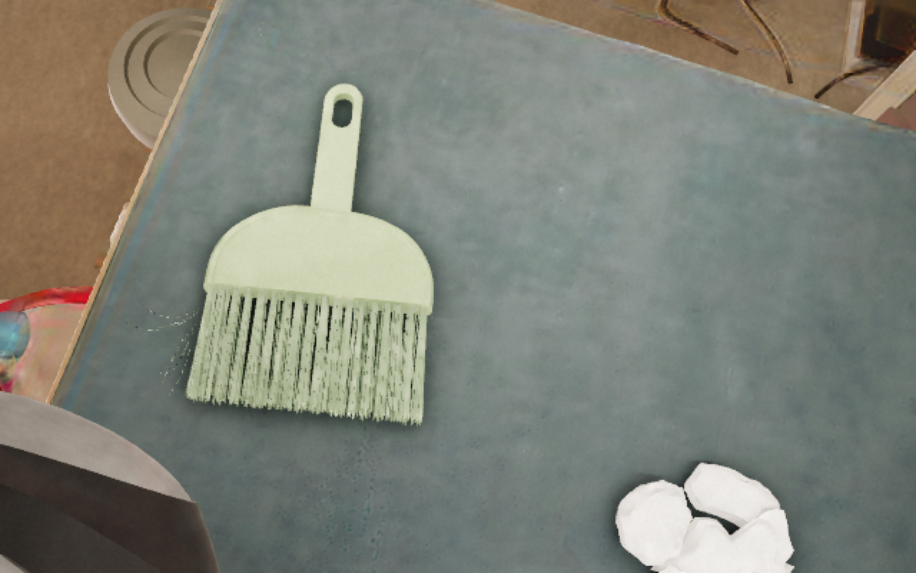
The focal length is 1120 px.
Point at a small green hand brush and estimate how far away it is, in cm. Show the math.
Pixel: (329, 270)
Opposite edges: (220, 238), (426, 259)
Size in pixels = √((426 − 220)² + (259 − 238)²) = 207 px
True size ≈ 11.2 cm
Distance from the camera = focal length × true size / size in pixels = 1120 × 11.2 / 207 = 60.6 cm
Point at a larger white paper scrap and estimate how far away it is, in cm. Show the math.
Pixel: (727, 483)
Opposite edges: (722, 518), (741, 474)
Size in pixels = √((741 − 722)² + (518 − 474)²) = 48 px
True size ≈ 2.6 cm
Distance from the camera = focal length × true size / size in pixels = 1120 × 2.6 / 48 = 60.7 cm
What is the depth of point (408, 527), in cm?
57.6
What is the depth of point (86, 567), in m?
0.203
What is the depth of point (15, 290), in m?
1.315
